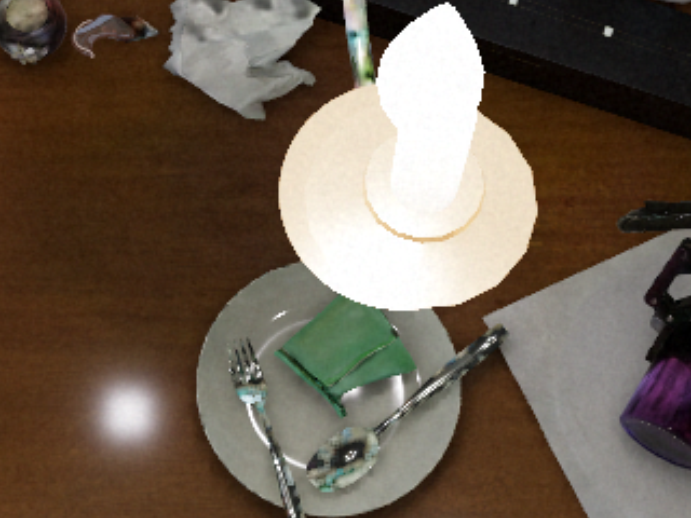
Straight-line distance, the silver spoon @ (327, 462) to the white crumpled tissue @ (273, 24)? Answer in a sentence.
As the crow flies, the silver spoon @ (327, 462) to the white crumpled tissue @ (273, 24) is 0.4 meters.

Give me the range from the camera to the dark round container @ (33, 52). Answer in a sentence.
The image puts the dark round container @ (33, 52) at a depth of 1.8 meters.

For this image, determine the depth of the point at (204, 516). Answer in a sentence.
The distance between the lens and the point at (204, 516) is 1.7 meters.

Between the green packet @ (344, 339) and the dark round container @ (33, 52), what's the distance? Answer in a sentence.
The distance separating the green packet @ (344, 339) and the dark round container @ (33, 52) is roughly 0.4 meters.

